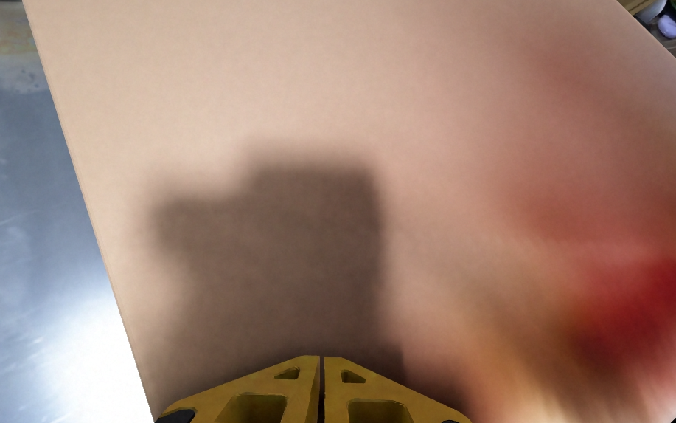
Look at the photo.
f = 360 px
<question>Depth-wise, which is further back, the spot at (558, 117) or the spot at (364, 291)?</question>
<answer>The spot at (558, 117).</answer>
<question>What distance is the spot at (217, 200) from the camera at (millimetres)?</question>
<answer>Approximately 111 millimeters.</answer>
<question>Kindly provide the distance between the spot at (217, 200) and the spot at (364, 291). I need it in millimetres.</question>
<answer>Approximately 54 millimeters.</answer>
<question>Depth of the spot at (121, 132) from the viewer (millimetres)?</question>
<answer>Approximately 112 millimeters.</answer>
